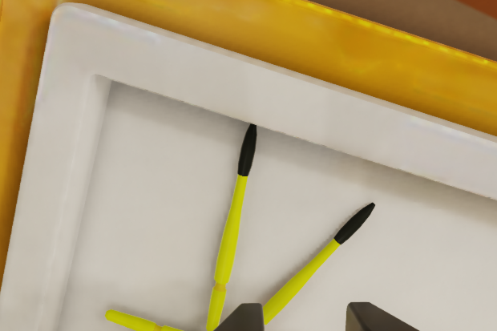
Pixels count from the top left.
Prompt: Determine the axial distance between the fingertips and the point at <71, 210>. (in centimeters) Digits only.
Response: 3.7

Prompt: What's the image-vertical offset of the yellow stick at <228, 236> from the gripper's line in the wrist camera in centimeters? Digits only. Positive means up.
Response: 0.3

Prompt: How long is a straight line from the fingertips to the point at <235, 296> in centimeters? Digits only.
Response: 5.1

